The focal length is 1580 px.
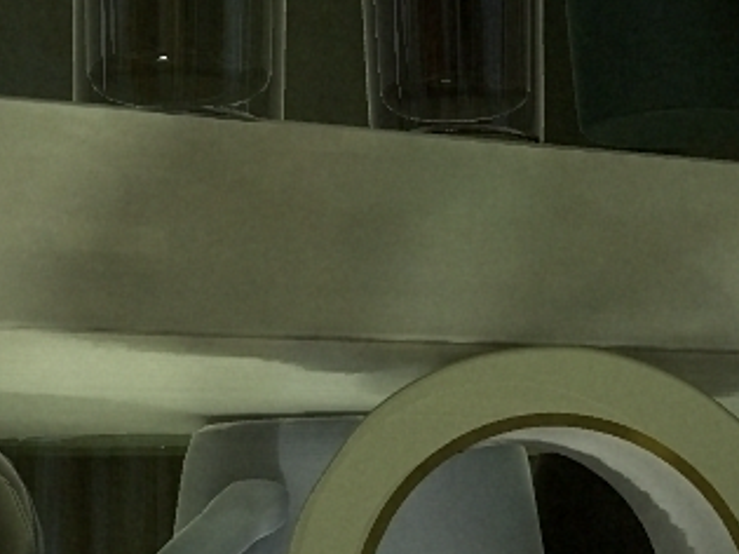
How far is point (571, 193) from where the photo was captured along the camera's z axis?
0.174 metres

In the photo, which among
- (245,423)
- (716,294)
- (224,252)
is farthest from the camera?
(245,423)

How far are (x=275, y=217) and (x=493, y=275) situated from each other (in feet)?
0.083

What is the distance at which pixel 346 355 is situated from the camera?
7.08 inches

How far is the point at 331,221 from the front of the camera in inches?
6.37

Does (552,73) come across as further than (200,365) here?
Yes

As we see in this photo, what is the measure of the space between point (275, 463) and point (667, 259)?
0.374ft

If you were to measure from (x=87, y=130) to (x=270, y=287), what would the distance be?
0.078ft

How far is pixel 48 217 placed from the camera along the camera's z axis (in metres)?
0.150

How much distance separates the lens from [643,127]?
0.501 metres

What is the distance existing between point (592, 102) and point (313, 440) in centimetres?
24.5

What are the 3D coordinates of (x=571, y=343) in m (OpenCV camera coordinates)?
(0.022, 0.007, 0.172)

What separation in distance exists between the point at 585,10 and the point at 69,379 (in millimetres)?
322

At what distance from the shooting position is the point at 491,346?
0.560 feet

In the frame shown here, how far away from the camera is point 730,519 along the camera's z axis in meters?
0.164

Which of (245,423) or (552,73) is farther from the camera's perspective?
(552,73)

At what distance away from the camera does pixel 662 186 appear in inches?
7.05

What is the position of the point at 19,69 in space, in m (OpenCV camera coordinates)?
(-0.106, -0.063, 0.476)

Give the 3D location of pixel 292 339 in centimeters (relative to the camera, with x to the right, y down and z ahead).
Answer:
(-0.8, 0.6, 16.1)

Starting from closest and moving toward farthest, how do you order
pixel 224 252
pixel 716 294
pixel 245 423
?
pixel 224 252, pixel 716 294, pixel 245 423

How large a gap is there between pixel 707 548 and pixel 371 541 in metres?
0.040

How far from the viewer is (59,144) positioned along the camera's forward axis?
151 millimetres

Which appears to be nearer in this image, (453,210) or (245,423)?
(453,210)
